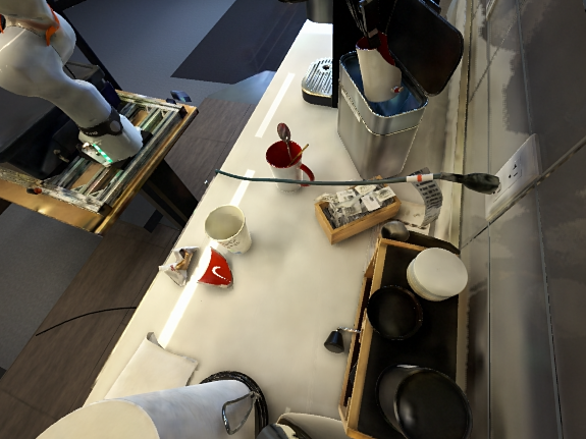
Query: camera to the shallow round black container located at column 384, row 316 distance pls
[A] 9.7 cm
[B] 18.6 cm
[C] 35.5 cm
Result: [C] 35.5 cm
Query: Between the silver crumpled wrapper located at column 178, row 273 and the point at column 335, row 73, what's closest to the camera?
[A] the silver crumpled wrapper located at column 178, row 273
[B] the point at column 335, row 73
Result: [A] the silver crumpled wrapper located at column 178, row 273
Query: How do the point at column 80, row 275 and the point at column 320, row 21 compare, which is closer to the camera?
[A] the point at column 80, row 275
[B] the point at column 320, row 21
Result: [B] the point at column 320, row 21
